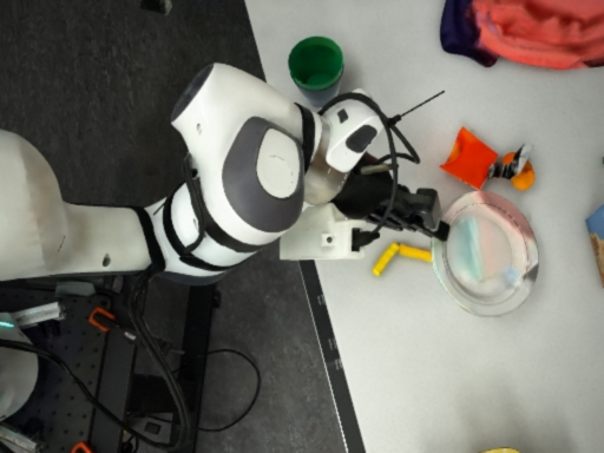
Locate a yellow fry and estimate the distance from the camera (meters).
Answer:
[380,266], 0.880 meters

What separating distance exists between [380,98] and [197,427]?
3.493 feet

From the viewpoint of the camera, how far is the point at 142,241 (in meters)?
0.581

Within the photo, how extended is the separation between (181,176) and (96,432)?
1069mm

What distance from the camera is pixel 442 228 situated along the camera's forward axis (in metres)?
0.752

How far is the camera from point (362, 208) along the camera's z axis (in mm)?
668

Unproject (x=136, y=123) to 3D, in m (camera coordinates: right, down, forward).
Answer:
(-0.532, -0.331, 2.005)

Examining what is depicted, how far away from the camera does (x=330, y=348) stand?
3.057 feet

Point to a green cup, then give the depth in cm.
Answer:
(312, 58), 94.0 cm

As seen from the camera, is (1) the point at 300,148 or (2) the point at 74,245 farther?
(1) the point at 300,148

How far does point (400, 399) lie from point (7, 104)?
1.789 m

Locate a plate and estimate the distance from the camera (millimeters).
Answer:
(478, 258), 788 millimeters

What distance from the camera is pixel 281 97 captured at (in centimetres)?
60.5

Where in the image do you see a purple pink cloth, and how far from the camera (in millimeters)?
(458, 38), 962 millimeters

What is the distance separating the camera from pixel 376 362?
85.7 cm

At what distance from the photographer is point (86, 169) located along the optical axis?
198.1 cm

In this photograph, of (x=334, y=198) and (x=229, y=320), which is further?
(x=229, y=320)

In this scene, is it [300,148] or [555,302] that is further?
[555,302]

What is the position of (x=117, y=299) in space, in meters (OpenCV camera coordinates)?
(-0.306, 0.120, 1.037)

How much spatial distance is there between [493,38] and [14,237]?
0.783 meters

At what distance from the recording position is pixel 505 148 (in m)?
0.921
